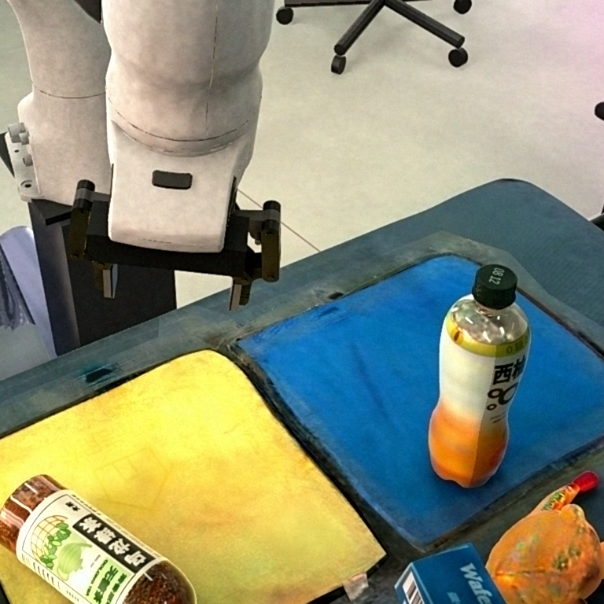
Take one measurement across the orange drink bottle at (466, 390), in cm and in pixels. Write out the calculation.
Actual span ≈ 5.6 cm
Edge pixels: (439, 385), (512, 399)
Span in the image = √((512 − 439)² + (399 − 385)²) = 74 px
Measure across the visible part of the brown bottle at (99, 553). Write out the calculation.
Actual span ≈ 6.4 cm
Edge pixels: (67, 598), (119, 526)
Span in the image = √((119 − 67)² + (598 − 526)²) = 89 px
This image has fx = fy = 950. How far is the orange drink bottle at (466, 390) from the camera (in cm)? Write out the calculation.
Depth = focal length × actual span ÷ span in the image = 950 × 5.6 ÷ 74 = 71.9 cm
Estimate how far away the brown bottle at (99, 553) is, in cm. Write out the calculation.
Depth = focal length × actual span ÷ span in the image = 950 × 6.4 ÷ 89 = 68.3 cm
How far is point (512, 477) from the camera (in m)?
0.813
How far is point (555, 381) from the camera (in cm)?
89.5
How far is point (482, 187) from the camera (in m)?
1.134
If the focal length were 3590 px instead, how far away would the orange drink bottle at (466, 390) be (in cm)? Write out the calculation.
Depth = focal length × actual span ÷ span in the image = 3590 × 5.6 ÷ 74 = 271.7 cm
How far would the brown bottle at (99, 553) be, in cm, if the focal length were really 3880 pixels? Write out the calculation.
Depth = focal length × actual span ÷ span in the image = 3880 × 6.4 ÷ 89 = 279.0 cm
